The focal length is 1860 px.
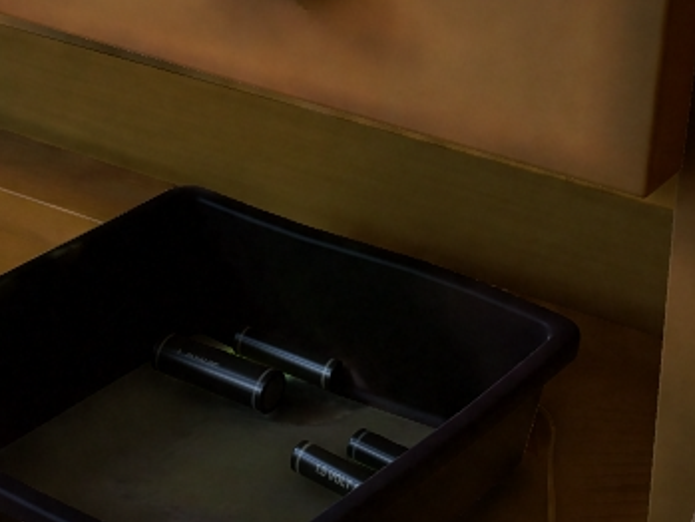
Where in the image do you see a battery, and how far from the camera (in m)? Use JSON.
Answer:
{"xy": [319, 375], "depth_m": 0.626}

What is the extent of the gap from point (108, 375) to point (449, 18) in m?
0.259

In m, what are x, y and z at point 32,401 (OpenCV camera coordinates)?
(-0.104, 0.047, 0.614)

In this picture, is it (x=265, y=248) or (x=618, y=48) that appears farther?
(x=265, y=248)

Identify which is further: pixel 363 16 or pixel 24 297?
pixel 24 297

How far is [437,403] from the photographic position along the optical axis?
0.608 m

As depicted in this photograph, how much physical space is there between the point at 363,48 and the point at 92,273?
0.214 m

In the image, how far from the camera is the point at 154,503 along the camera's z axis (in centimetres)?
57.5

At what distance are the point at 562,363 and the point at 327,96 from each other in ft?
0.478

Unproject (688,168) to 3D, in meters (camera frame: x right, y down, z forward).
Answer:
(0.077, -0.021, 0.424)

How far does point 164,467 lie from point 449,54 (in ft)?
0.711

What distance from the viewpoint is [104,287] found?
632 mm

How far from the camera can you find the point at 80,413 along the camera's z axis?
620 millimetres

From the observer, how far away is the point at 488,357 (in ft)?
1.930

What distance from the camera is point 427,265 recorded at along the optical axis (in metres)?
0.598

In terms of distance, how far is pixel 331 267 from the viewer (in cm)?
61.7

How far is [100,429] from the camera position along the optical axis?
61.1 cm

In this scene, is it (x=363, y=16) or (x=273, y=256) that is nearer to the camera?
(x=363, y=16)
